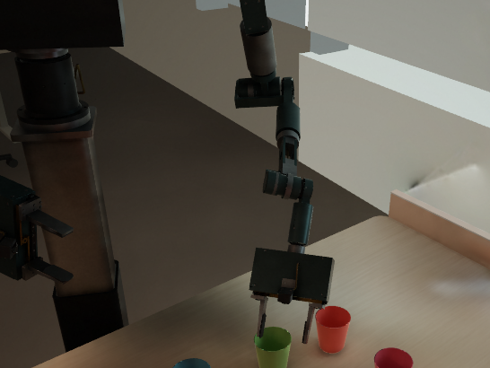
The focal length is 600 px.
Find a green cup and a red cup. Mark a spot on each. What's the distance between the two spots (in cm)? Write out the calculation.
Green cup: pixel (274, 355), depth ≈ 120.0 cm
Red cup: pixel (335, 331), depth ≈ 126.6 cm
Offset across the image ≈ 12.9 cm
Depth offset = 126.6 - 120.0 = 6.6 cm
Distance = √(offset across the image² + depth offset²) = √(12.9² + 6.6²) = 14.5 cm
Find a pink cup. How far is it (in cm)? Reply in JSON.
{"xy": [389, 363], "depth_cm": 122.7}
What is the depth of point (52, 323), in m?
2.496
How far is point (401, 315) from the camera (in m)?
1.437
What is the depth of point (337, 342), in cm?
128.9
